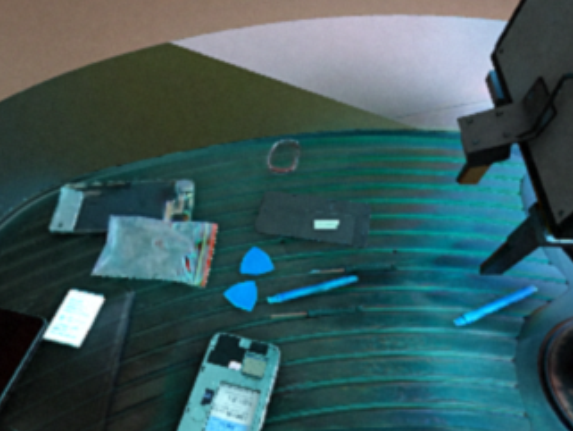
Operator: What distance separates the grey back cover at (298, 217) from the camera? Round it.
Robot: I'd estimate 18 inches.
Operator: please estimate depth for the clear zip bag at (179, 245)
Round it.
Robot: Roughly 17 inches from the viewpoint.
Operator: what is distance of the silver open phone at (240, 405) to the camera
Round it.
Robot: Looks like 13 inches.
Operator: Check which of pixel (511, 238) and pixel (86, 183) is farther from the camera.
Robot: Looks like pixel (86, 183).
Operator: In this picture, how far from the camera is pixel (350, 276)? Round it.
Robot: 16 inches.
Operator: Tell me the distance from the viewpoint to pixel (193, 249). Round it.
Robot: I'd say 16 inches.
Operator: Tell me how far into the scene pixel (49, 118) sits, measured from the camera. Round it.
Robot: Pixel (49, 118) sits about 22 inches away.
